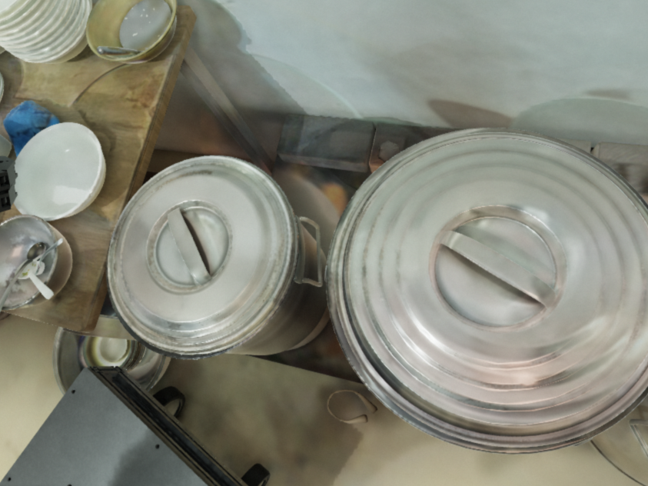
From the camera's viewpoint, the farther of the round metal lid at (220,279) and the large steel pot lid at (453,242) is the round metal lid.
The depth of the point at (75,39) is 78.4 centimeters.
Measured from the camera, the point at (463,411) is 48.5 centimeters away.
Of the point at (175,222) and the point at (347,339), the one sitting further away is the point at (175,222).
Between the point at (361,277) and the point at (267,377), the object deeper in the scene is the point at (267,377).
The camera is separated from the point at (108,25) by 80.5 centimeters.
